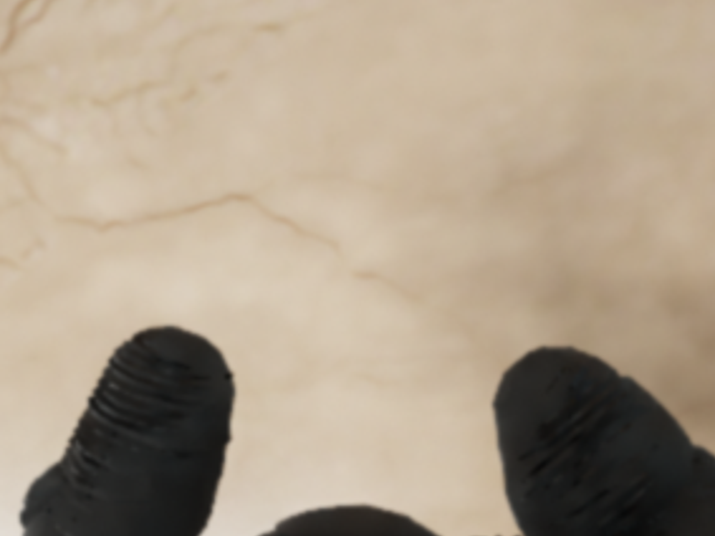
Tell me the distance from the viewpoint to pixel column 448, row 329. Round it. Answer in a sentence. Pixel column 448, row 329 sits about 21 centimetres away.
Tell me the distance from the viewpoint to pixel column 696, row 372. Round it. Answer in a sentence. Pixel column 696, row 372 sits about 20 centimetres away.
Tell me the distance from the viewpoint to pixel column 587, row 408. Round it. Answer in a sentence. Pixel column 587, row 408 sits about 13 centimetres away.
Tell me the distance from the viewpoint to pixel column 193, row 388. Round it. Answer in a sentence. Pixel column 193, row 388 sits about 13 centimetres away.
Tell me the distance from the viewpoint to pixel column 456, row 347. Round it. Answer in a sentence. Pixel column 456, row 347 sits about 21 centimetres away.
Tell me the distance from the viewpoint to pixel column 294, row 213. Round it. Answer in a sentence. Pixel column 294, row 213 sits about 21 centimetres away.
